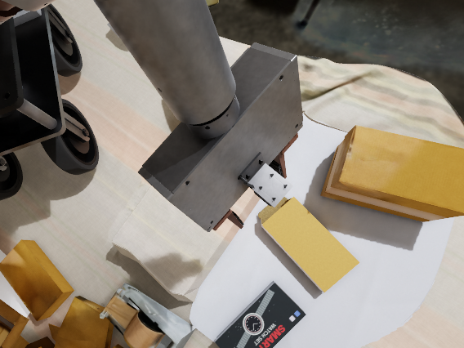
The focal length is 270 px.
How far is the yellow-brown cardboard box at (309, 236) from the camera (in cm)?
59.7
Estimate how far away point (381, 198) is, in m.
0.53
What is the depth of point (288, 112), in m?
0.23
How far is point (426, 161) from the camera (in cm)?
48.4
